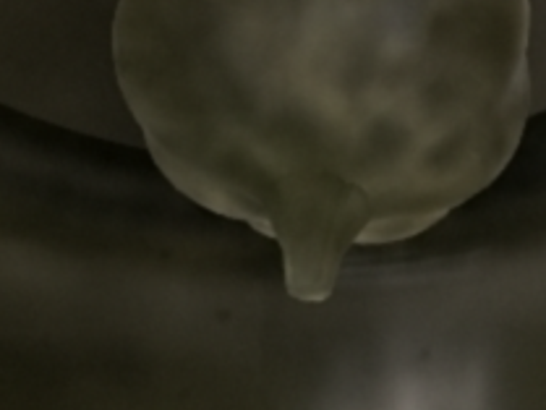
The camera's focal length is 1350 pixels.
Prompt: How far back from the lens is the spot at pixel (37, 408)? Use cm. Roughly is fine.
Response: 19 centimeters

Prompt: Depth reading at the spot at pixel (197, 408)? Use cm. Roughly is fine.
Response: 20 centimeters

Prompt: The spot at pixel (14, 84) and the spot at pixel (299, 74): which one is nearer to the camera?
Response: the spot at pixel (299, 74)

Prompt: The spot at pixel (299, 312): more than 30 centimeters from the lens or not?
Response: no

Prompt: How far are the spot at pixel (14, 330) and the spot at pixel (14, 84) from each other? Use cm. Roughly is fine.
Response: 4 centimeters

